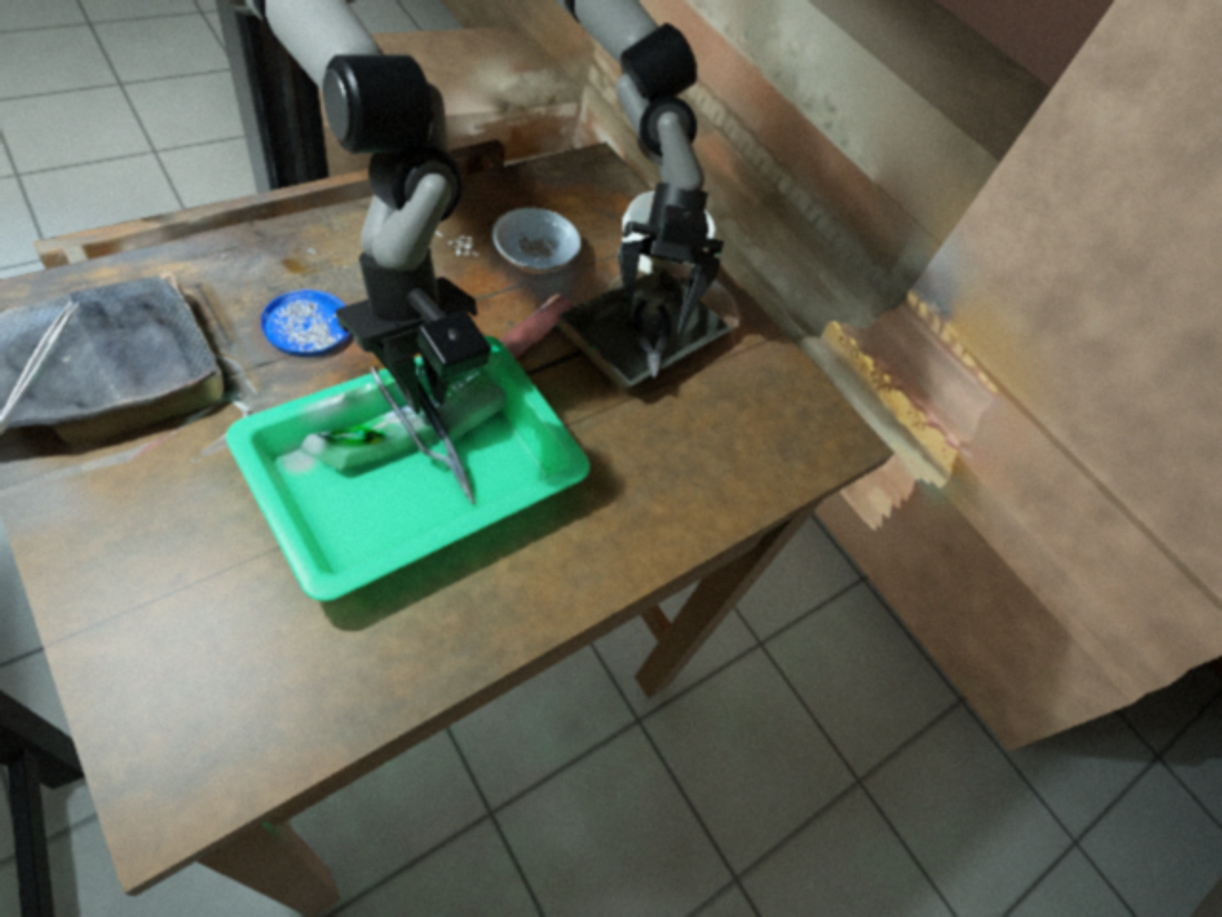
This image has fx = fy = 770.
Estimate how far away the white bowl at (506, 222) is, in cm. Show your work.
Actual size ≈ 10.0 cm
Edges: (492, 240), (579, 240)
Size in pixels = 579 - 492 = 87 px
Distance = focal length * actual size / size in pixels = 770 * 10.0 / 87 = 88.5 cm
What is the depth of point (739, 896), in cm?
133.2
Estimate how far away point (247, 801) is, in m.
0.54
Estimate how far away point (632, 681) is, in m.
1.51
